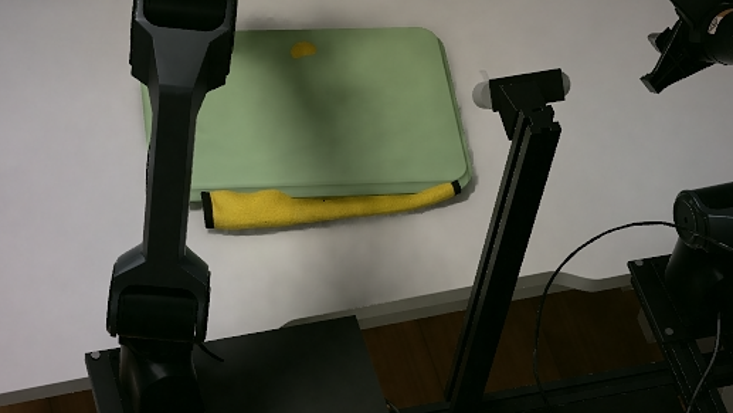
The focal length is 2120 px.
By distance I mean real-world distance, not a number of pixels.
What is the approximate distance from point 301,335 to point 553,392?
285 millimetres

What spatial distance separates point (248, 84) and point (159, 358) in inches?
20.04

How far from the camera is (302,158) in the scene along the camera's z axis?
2429 millimetres

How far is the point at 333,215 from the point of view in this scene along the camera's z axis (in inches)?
94.29

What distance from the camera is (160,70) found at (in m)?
1.96

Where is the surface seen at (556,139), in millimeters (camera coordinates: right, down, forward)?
(170, -60, 1898)

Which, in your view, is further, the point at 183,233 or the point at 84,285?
the point at 84,285

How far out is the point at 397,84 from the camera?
8.271 feet

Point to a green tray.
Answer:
(308, 144)

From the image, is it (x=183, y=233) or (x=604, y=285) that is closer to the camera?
(x=183, y=233)

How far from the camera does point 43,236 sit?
7.698 ft

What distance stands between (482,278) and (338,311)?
0.29 metres

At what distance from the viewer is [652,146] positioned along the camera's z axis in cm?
253.5

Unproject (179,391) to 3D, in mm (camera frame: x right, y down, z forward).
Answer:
(-185, 182, 2101)

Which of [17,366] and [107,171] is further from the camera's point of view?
[107,171]

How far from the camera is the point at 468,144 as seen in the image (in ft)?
8.21

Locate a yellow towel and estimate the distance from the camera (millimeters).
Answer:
(230,205), 2375 millimeters

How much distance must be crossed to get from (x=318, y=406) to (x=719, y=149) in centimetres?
66.0

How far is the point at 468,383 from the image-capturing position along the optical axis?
86.56 inches
